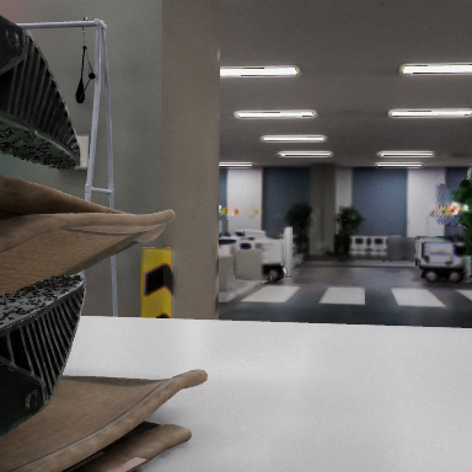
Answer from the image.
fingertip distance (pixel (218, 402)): 0.126 m
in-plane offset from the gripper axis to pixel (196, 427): 0.033 m to the right and 0.090 m down
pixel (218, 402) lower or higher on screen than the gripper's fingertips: lower
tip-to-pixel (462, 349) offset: 0.185 m to the right, 0.094 m down and 0.213 m forward
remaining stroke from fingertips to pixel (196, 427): 0.046 m
